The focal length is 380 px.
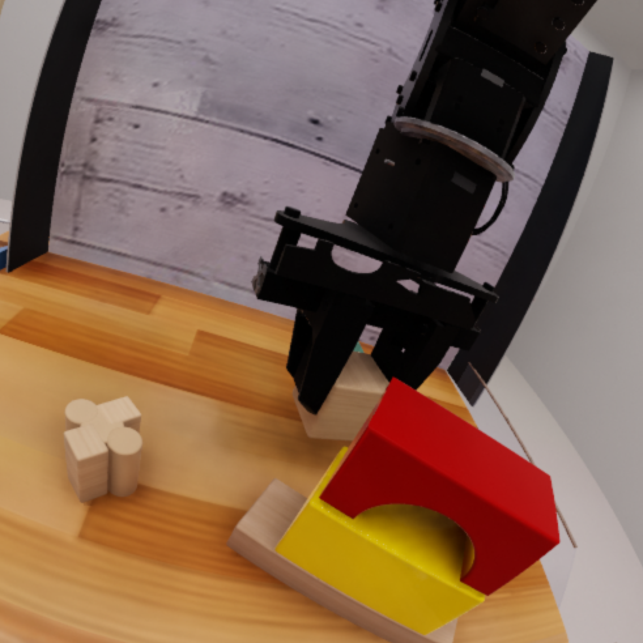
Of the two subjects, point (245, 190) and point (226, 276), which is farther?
point (226, 276)

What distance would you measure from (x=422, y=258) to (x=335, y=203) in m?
0.143

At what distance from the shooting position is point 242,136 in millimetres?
225

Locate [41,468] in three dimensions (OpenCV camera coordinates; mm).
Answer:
(-100, 52, 105)

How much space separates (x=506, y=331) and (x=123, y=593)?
0.288 metres

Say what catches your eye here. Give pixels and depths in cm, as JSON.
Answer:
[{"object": "natural wood plank", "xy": [248, 543], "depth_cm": 10.9}]

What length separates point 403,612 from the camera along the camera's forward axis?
0.307 ft

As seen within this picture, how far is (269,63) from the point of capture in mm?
205

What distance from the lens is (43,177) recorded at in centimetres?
19.9

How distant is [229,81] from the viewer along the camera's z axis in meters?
0.207

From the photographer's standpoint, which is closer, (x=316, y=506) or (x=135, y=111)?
(x=316, y=506)

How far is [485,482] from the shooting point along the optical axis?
0.269 feet

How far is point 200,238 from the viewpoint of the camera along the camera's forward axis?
0.254 m

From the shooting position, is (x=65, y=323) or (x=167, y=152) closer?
(x=65, y=323)

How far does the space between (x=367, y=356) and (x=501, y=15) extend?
5.74 inches

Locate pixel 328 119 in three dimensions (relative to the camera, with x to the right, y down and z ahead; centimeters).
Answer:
(0.9, -13.1, 22.7)

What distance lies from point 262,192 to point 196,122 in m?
0.065

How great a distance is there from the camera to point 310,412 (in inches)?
5.74
